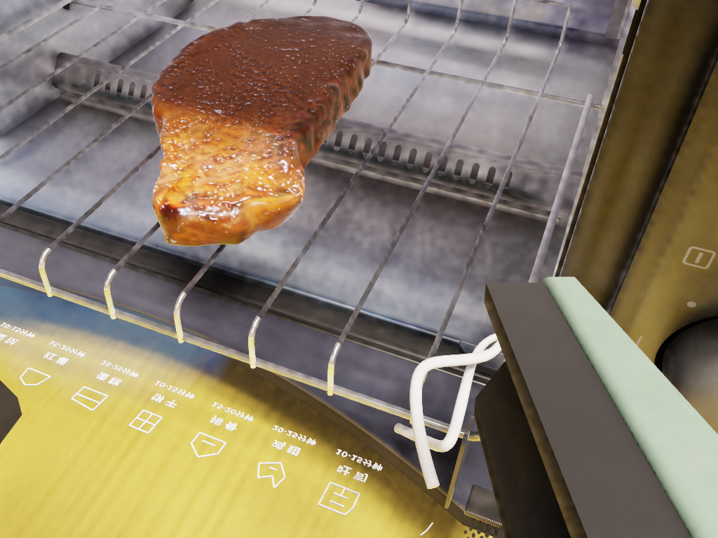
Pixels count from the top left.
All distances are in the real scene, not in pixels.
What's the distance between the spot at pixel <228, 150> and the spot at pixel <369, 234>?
Looks like 75 millimetres.
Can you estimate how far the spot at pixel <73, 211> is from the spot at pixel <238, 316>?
My estimate is 84 millimetres.
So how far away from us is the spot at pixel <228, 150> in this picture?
Somewhere near 189 millimetres.
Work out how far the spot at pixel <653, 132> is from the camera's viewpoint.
Estimated at 126 millimetres.
